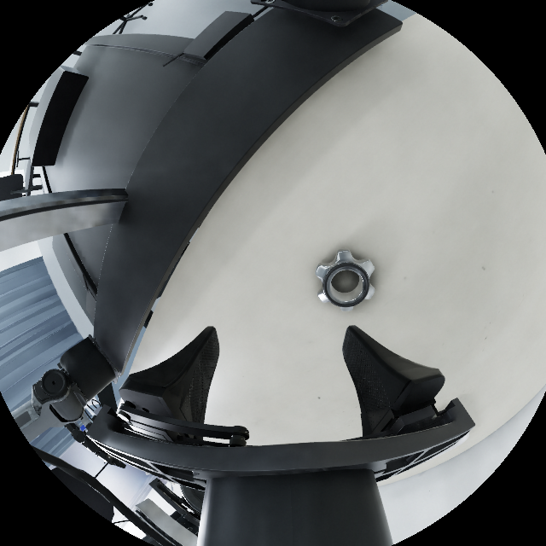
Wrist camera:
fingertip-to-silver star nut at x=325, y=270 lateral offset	0.036 metres to the right.
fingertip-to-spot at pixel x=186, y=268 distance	0.137 metres.
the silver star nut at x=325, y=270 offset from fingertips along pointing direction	0.045 metres.
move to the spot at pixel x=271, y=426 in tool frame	0.008 metres to the left, 0.228 metres down, 0.058 metres forward.
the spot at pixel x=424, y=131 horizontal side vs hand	Right.
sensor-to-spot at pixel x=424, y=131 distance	0.110 metres.
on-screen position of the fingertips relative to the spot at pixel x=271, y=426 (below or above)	Above.
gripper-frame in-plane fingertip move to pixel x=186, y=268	0.099 metres to the left, 0.020 metres up.
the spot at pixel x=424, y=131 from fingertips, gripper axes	0.123 metres to the right, 0.161 metres up, 0.039 metres forward.
